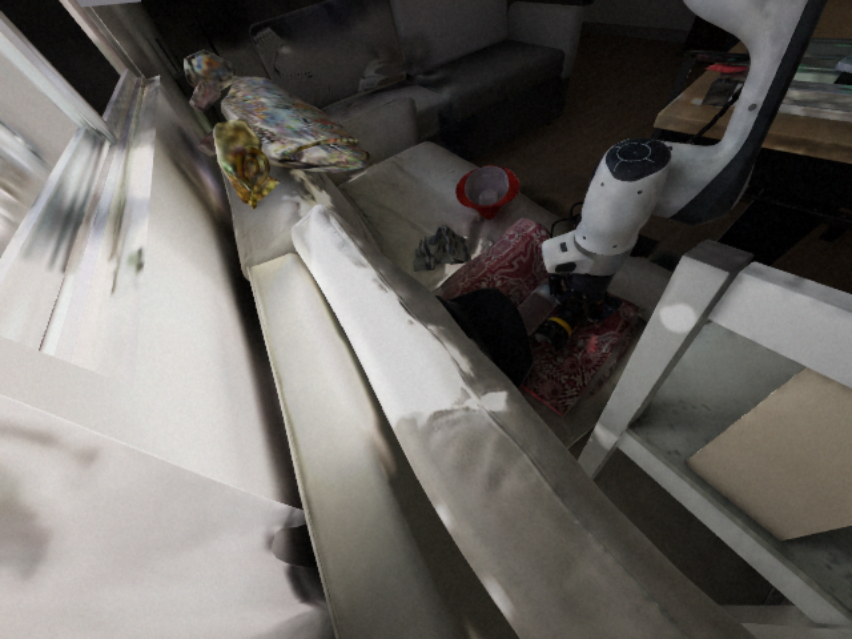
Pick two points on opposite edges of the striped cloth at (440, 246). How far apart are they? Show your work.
Actual size: about 18.3 cm
Endpoints: (415, 252), (469, 241)
Size in the image = sqrt((469 - 415)^2 + (252 - 241)^2) = 55 px
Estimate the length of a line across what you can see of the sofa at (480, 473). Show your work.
Actual size: about 16.3 cm
Endpoints: (438, 514), (540, 417)
Size in the image = sqrt((540 - 438)^2 + (514 - 417)^2) = 141 px
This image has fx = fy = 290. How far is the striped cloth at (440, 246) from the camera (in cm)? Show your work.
Depth = focal length * actual size / size in the image = 290 * 18.3 / 55 = 96.5 cm
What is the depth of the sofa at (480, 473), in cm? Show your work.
Depth = focal length * actual size / size in the image = 290 * 16.3 / 141 = 33.5 cm
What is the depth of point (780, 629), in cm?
30.7
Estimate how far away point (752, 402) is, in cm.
35.6
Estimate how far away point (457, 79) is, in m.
1.834
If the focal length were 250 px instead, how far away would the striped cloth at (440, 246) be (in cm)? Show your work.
Depth = focal length * actual size / size in the image = 250 * 18.3 / 55 = 83.2 cm
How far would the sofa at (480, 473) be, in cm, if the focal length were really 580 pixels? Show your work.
Depth = focal length * actual size / size in the image = 580 * 16.3 / 141 = 67.0 cm
